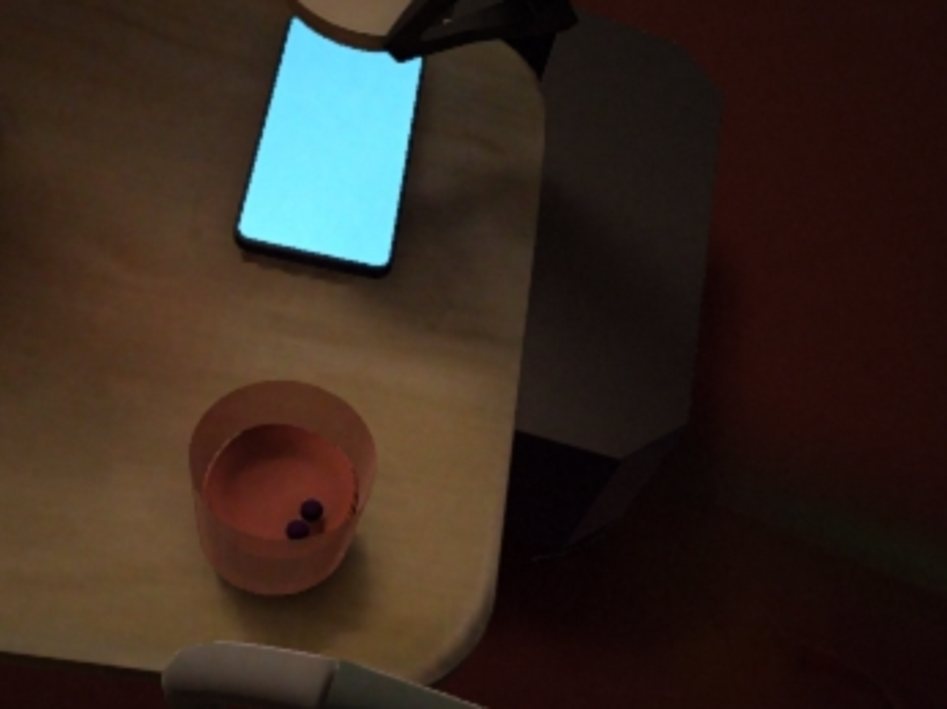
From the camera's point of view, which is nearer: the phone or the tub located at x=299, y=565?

When the phone and the tub located at x=299, y=565 are compared by distance to the camera, the closer is the tub.

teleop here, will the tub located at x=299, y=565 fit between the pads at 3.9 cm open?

no

